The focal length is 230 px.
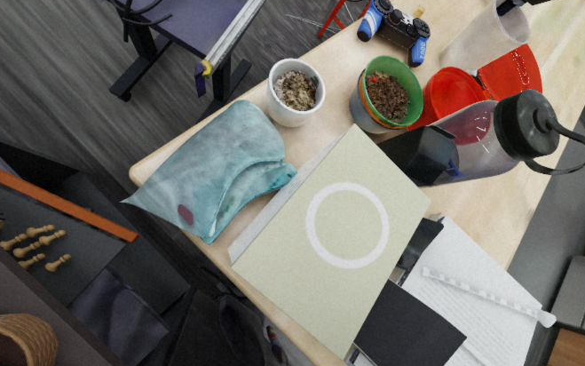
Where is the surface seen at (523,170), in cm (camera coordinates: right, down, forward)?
(56.7, -3.1, 52.2)

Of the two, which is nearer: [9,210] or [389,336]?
[389,336]

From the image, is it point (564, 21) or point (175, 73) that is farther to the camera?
point (175, 73)

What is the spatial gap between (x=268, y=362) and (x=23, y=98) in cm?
176.8

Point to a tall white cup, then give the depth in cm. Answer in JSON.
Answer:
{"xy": [472, 49], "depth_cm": 42.8}

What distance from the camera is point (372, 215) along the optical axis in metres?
0.199

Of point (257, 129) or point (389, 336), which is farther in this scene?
point (257, 129)

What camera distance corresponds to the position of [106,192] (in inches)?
45.03

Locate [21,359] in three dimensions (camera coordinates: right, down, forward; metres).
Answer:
(-0.393, 0.259, 0.350)

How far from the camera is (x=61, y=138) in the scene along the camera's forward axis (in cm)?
115.8

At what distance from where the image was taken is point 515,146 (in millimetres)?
212

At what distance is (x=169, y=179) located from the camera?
270mm

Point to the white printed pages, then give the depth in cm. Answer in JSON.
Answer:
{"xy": [495, 322], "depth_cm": 32.8}

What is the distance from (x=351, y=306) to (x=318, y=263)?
0.147ft

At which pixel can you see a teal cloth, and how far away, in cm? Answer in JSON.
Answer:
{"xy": [235, 140], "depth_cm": 30.4}

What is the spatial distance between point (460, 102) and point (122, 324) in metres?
0.978

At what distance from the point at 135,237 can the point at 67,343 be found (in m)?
0.277

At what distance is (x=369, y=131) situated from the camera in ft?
1.305

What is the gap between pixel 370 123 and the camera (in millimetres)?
368

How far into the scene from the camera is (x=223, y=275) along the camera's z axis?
1.238m
